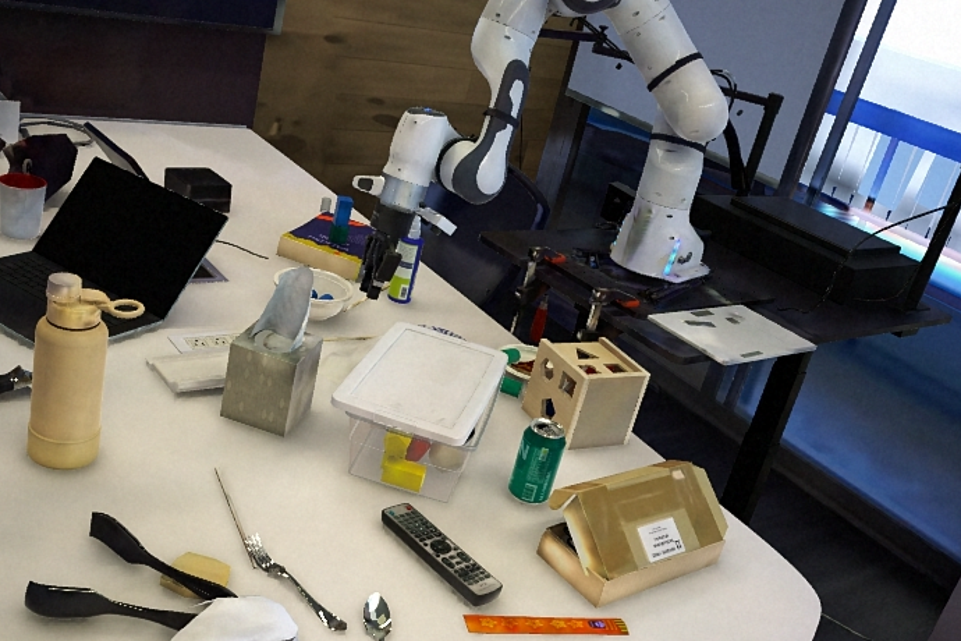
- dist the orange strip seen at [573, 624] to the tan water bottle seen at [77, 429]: 2.3 feet.
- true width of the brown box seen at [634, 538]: 0.5 feet.
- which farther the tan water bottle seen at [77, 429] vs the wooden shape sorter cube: The wooden shape sorter cube.
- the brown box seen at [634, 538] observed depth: 4.6 feet.
